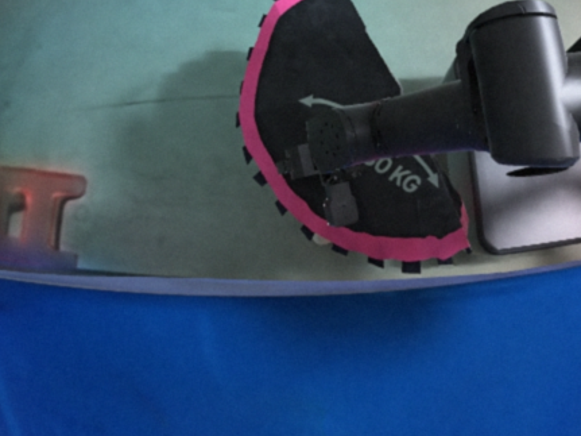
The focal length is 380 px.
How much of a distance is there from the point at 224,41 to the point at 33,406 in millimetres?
1392

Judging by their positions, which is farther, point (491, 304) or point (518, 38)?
point (491, 304)

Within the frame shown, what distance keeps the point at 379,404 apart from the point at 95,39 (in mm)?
1817

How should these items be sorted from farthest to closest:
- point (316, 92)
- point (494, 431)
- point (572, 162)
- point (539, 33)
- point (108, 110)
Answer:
point (108, 110) > point (316, 92) > point (494, 431) > point (572, 162) > point (539, 33)

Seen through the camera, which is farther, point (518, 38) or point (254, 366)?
point (254, 366)

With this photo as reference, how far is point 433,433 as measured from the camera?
0.538 metres

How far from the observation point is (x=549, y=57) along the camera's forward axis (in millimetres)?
203

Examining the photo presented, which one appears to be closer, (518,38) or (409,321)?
(518,38)

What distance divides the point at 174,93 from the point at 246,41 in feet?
1.159

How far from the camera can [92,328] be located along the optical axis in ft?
2.073

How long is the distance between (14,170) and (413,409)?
1.898 meters

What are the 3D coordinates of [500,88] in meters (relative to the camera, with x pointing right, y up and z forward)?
(0.148, 0.090, 0.229)

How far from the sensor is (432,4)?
129.5 cm

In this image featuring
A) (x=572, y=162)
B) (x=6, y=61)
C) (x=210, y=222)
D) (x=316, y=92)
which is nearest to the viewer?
(x=572, y=162)

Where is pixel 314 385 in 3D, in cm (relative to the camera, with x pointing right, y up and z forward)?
(3.4, -26.9, 57.2)

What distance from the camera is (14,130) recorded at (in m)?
1.540

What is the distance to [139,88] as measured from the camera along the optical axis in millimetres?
1441

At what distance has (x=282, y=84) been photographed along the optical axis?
31.81 inches

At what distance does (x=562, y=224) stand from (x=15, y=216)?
2.172 metres

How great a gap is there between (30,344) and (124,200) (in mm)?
839

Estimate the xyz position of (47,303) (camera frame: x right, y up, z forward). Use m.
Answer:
(-0.488, -0.180, 0.650)

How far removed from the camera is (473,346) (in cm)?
54.0

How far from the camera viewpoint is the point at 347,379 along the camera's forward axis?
56.5cm
